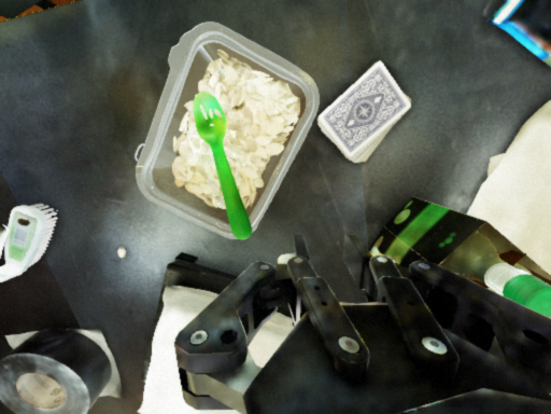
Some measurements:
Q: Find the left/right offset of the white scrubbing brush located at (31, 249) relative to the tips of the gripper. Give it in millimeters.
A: 371mm left.
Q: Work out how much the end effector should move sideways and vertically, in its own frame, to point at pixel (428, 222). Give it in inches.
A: 5.2in right, 0.5in down.
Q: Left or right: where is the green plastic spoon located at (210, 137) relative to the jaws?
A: Left.
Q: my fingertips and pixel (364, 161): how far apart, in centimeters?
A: 17.1cm.
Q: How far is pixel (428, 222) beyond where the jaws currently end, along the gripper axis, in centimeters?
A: 8.2cm.
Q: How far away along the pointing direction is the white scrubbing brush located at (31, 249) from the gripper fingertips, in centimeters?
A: 12.7cm.
